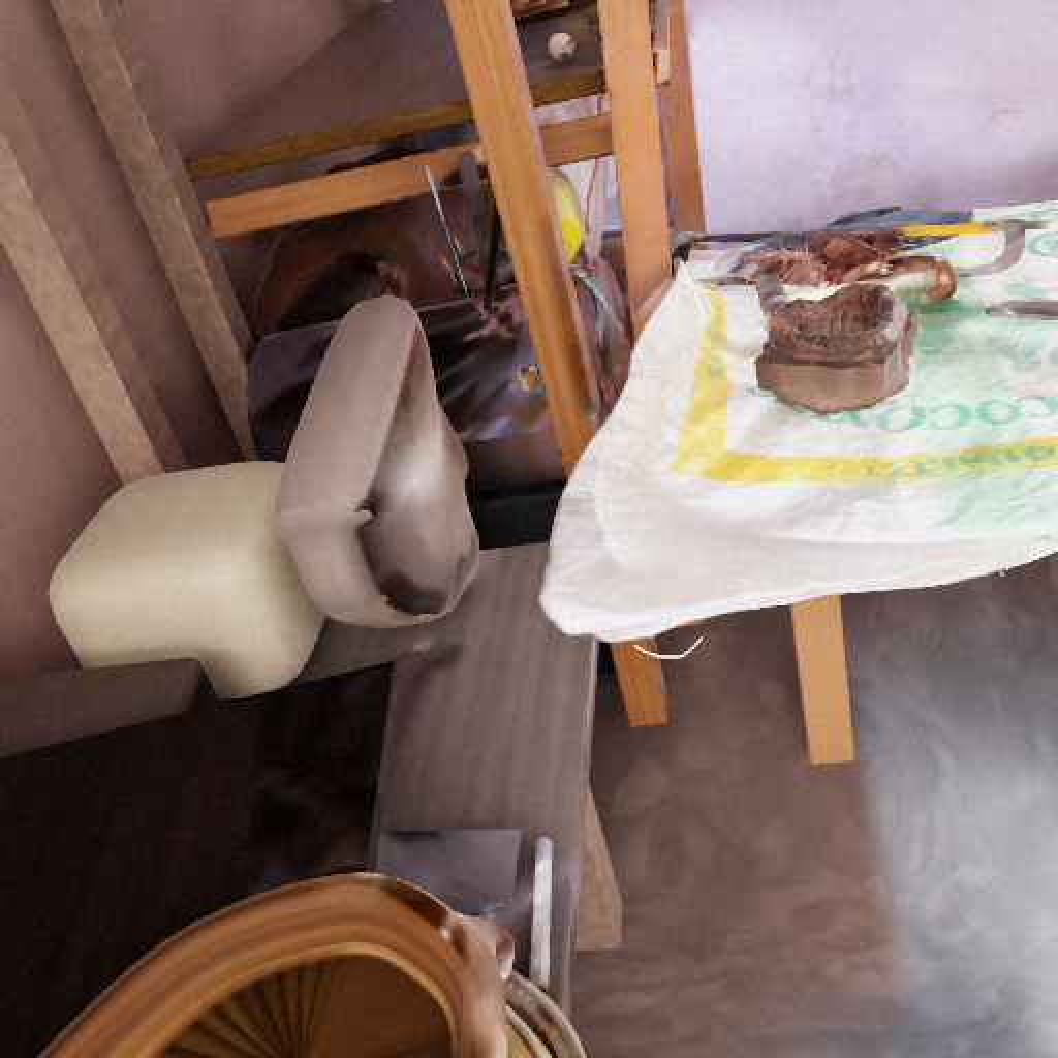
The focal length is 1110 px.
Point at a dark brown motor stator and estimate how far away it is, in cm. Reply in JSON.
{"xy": [829, 372], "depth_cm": 90.0}
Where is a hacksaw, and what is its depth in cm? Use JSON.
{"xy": [1017, 228], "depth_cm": 113.1}
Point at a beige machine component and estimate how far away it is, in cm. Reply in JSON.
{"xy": [397, 556], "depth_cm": 78.7}
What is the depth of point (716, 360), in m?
1.027
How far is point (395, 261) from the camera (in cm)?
123.2
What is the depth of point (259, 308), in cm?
126.0
